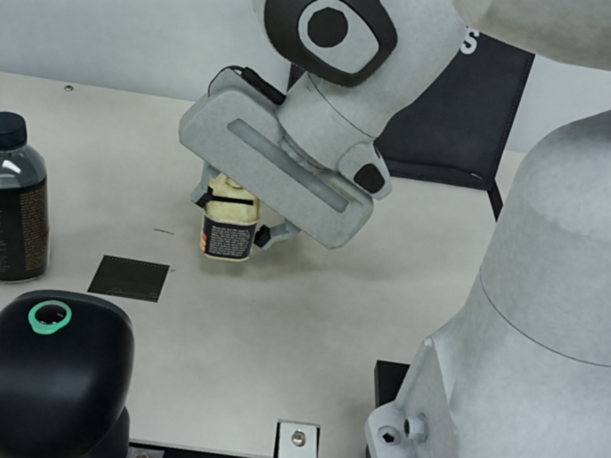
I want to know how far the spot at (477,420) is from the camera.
It's about 40.3 cm away.
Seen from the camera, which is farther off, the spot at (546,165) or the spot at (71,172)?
That would be the spot at (71,172).
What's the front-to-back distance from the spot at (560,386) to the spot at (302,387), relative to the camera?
28.1 cm farther.
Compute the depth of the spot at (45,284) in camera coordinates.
It's about 72.4 cm away.
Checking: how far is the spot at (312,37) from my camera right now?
Close to 56.2 cm.
